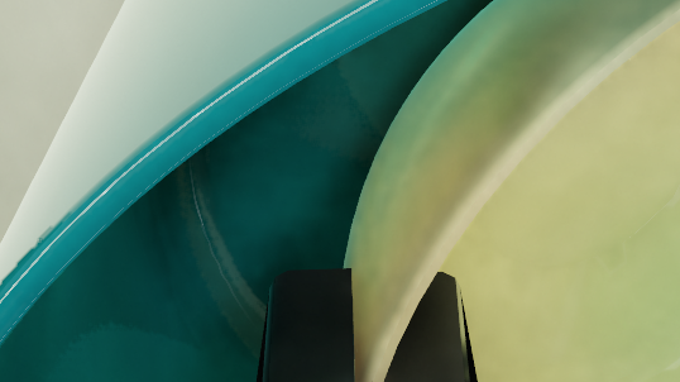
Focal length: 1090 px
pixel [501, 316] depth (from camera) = 5 inches
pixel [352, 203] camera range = 5 inches
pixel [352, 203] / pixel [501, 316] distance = 1 inch
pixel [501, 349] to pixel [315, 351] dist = 2 inches
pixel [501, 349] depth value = 5 inches
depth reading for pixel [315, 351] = 3 inches
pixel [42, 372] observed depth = 4 inches
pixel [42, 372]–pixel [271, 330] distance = 1 inch
